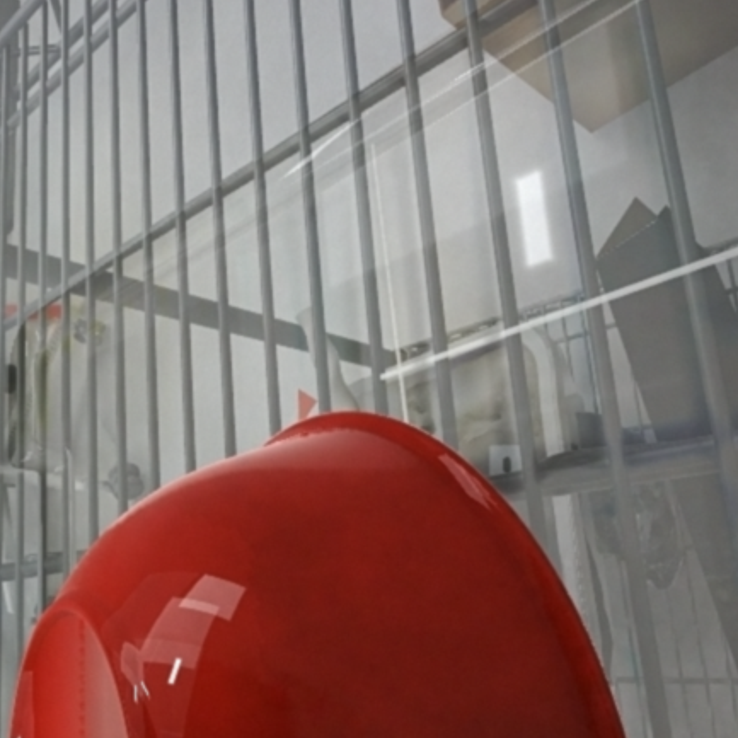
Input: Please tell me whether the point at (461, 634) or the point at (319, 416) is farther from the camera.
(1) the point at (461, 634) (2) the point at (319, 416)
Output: 2
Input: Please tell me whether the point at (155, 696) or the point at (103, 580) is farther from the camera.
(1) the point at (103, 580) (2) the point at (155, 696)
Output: 1
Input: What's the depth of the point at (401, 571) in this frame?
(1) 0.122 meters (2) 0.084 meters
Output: 1
